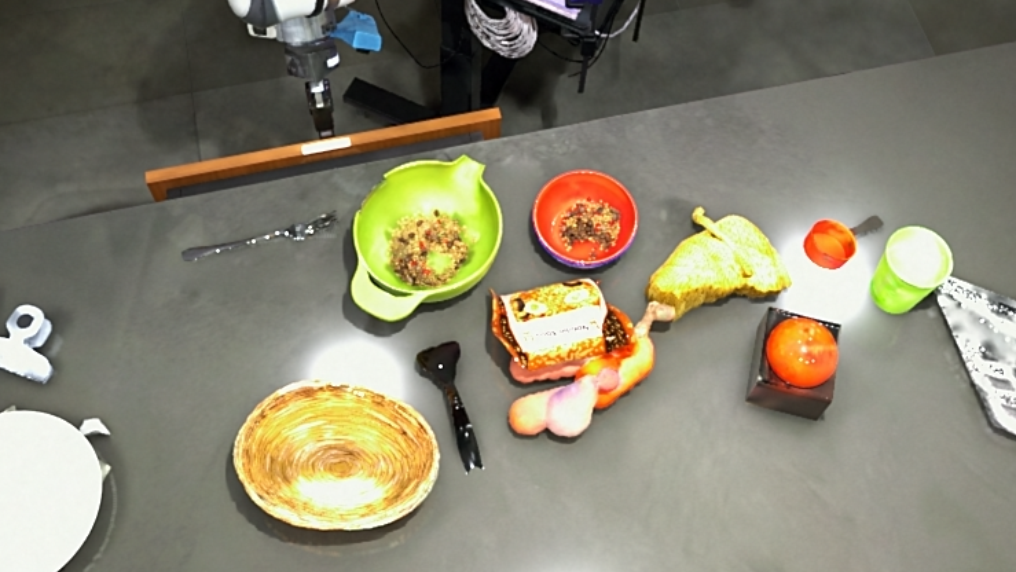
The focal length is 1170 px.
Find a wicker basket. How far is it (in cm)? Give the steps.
Position in the image: (336, 428)
Edges: (236, 453), (438, 453)
Size in the image = 438 - 236 = 202 px
Actual size ≈ 23.1 cm
Distance = focal length * actual size / size in the image = 1170 * 23.1 / 202 = 133.8 cm
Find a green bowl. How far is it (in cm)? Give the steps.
Position in the image: (403, 189)
Edges: (359, 257), (498, 208)
Size in the image = sqrt((498 - 359)^2 + (257 - 208)^2) = 147 px
Actual size ≈ 19.0 cm
Distance = focal length * actual size / size in the image = 1170 * 19.0 / 147 = 151.2 cm
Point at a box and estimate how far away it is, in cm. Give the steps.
Position in the image: (792, 344)
Edges: (753, 354), (835, 374)
Size in the image = sqrt((835 - 753)^2 + (374 - 354)^2) = 84 px
Actual size ≈ 10.9 cm
Distance = focal length * actual size / size in the image = 1170 * 10.9 / 84 = 151.8 cm
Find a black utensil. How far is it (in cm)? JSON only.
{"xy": [468, 447], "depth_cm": 143.5}
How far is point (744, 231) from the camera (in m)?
1.58
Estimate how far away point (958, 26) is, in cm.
304.5
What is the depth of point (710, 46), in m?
2.94
